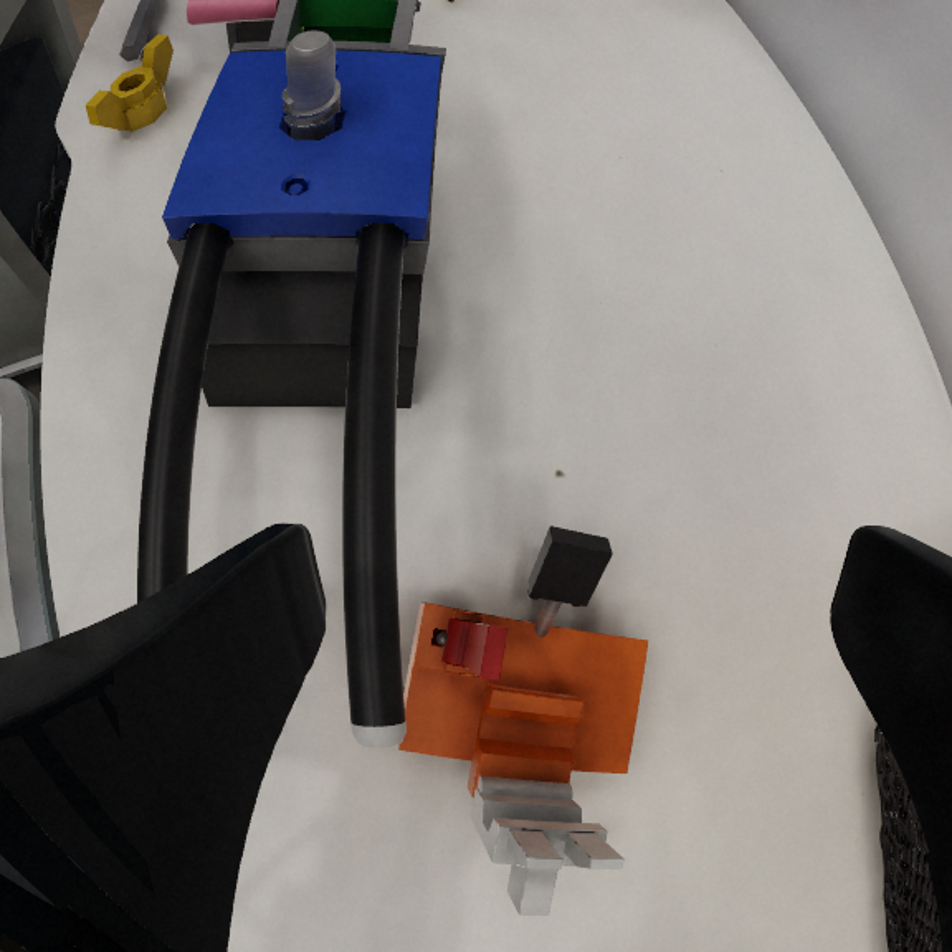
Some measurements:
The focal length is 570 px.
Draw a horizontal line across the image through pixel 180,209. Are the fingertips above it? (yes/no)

No

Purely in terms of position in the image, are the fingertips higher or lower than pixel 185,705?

Higher

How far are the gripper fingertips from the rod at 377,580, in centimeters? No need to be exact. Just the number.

7

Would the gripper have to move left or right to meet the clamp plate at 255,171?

left

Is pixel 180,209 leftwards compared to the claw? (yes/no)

Yes

